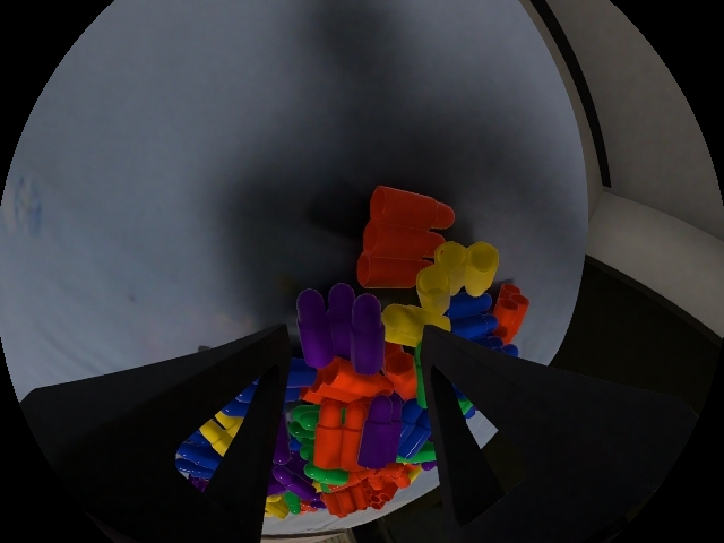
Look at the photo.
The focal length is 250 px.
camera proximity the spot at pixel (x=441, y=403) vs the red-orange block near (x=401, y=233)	the spot at pixel (x=441, y=403)
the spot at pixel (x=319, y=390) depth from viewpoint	113 millimeters
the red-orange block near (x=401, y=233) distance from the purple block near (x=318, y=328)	52 millimeters
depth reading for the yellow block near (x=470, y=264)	100 millimeters
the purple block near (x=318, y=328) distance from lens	103 millimeters
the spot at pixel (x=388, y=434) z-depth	104 millimeters
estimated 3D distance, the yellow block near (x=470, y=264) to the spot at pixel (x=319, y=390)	91 millimeters
